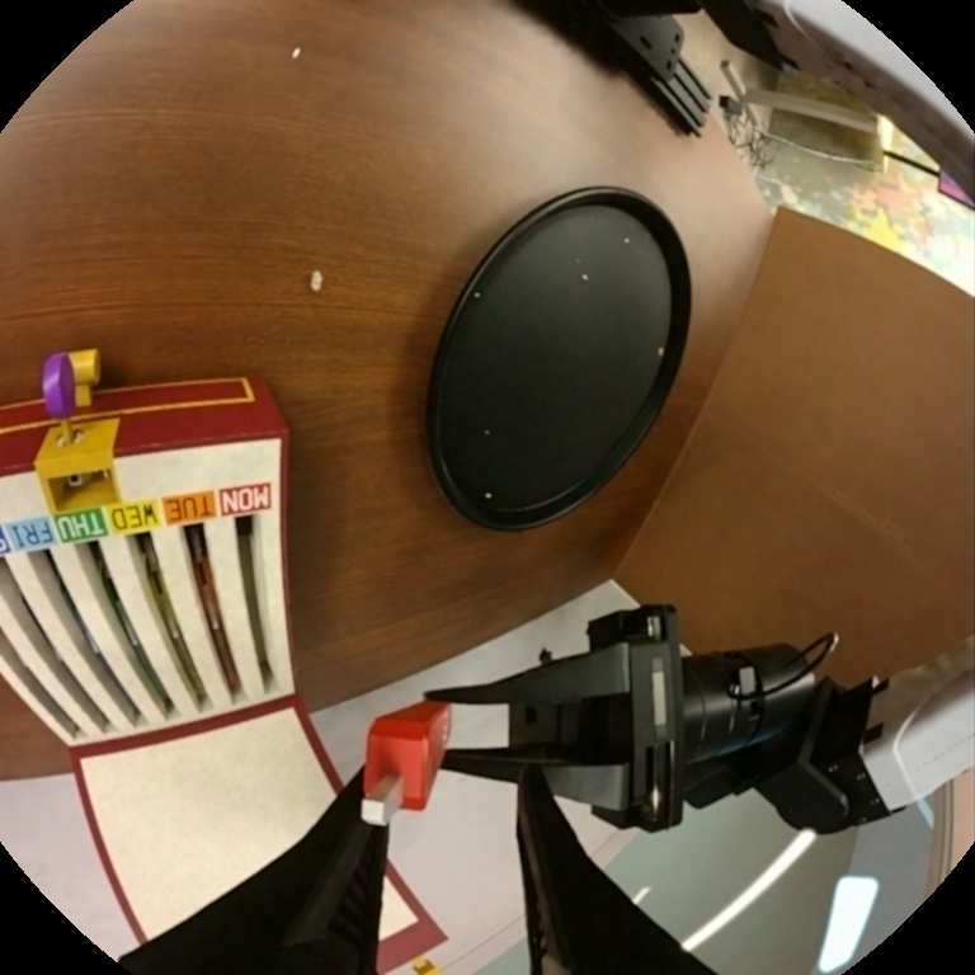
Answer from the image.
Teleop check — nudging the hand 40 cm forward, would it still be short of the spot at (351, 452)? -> no
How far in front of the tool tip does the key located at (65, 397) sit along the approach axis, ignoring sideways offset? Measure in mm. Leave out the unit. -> 46
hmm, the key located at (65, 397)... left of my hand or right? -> left
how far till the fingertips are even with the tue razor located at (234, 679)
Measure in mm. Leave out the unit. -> 126
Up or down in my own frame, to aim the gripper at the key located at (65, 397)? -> up
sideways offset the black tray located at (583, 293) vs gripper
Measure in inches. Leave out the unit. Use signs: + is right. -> +3.6
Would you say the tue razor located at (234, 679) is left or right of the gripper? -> left
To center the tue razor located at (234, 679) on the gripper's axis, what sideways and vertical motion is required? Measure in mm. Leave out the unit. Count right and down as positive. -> (-174, +108)
